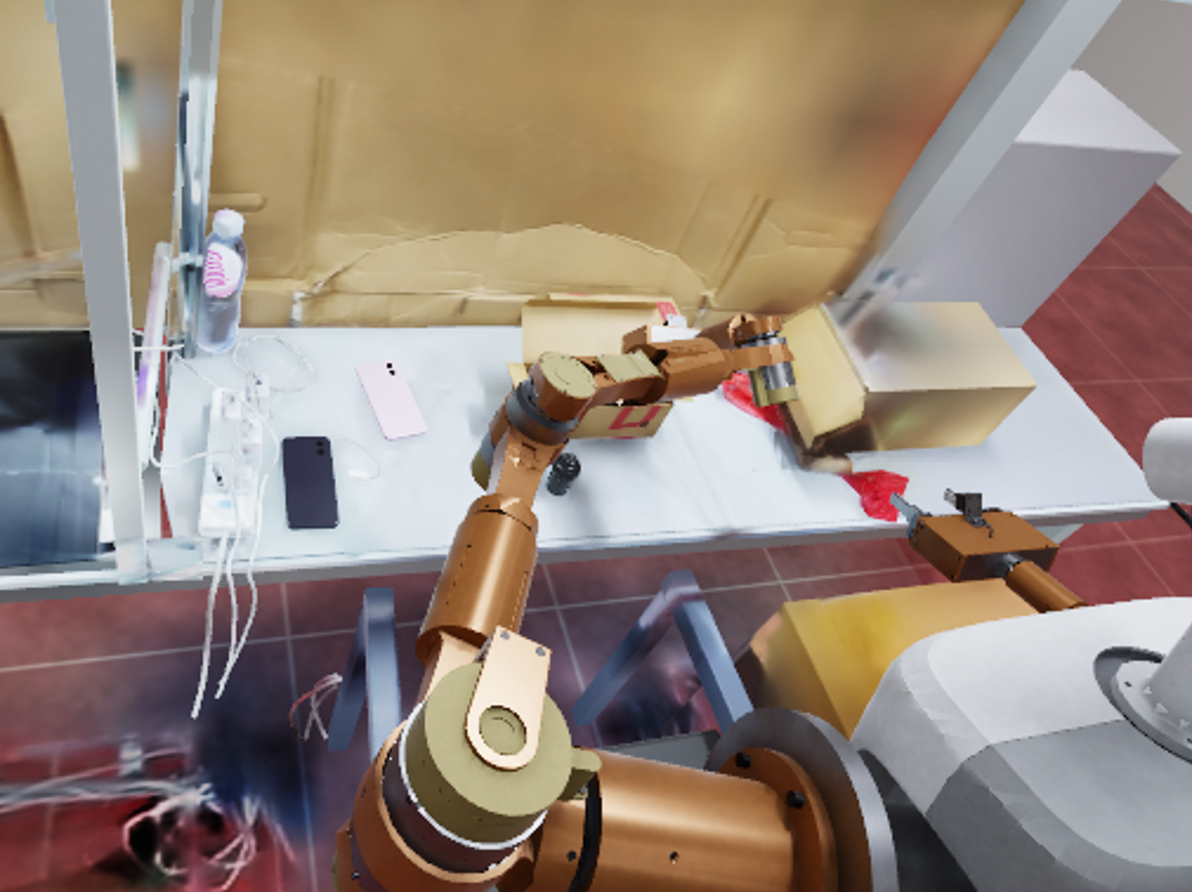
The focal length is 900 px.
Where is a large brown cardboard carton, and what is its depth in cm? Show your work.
Location: (931, 378)
Edges: (907, 302), (907, 448)
Apparent span = 448 - 302 = 146 px
True span ≈ 24.2 cm
Distance from the camera = focal length · true span / apparent span = 900 · 24.2 / 146 = 149.2 cm
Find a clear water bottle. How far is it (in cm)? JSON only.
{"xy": [223, 331], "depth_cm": 126.3}
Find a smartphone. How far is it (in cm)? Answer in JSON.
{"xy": [397, 411], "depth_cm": 129.2}
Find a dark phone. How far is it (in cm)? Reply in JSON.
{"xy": [319, 513], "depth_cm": 114.9}
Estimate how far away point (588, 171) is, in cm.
131.0
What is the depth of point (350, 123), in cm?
115.5
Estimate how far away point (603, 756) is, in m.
0.479
